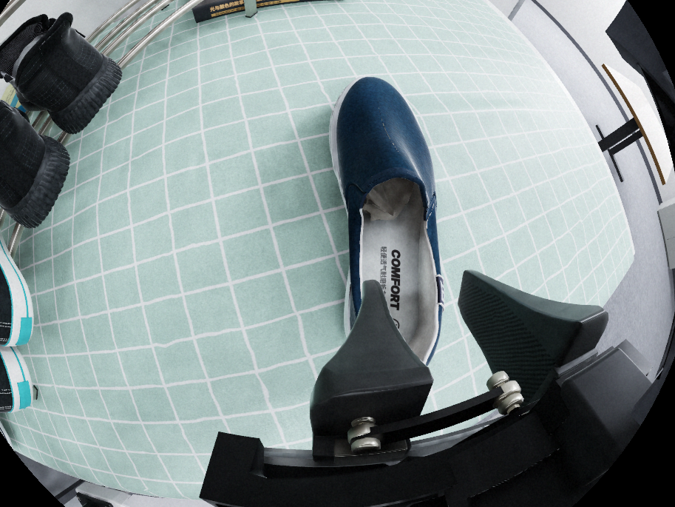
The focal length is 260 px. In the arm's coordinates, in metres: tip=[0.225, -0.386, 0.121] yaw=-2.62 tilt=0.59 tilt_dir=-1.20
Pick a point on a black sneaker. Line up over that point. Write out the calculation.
Black sneaker: at (70, 97)
Where the gripper would land: (374, 292)
Error right in the picture ~ -0.254 m
Error up in the picture ~ 0.145 m
Picture right, in the arm's axes = (cos(yaw), sin(yaw)) = (cos(-2.62), sin(-2.62)) = (-0.867, -0.498)
Picture up, in the arm's axes = (-sin(yaw), cos(yaw)) = (0.498, -0.867)
Move = error right * picture right + error up * picture up = -0.254 * (-0.867, -0.498) + 0.145 * (0.498, -0.867) = (0.292, 0.001) m
Goal = tip + move = (0.225, -0.386) + (0.292, 0.001) = (0.517, -0.385) m
Length of the move = sqrt(0.292**2 + 0.001**2) = 0.292 m
Lined up before the move (within 0.02 m)? 0.292 >= 0.02, so no
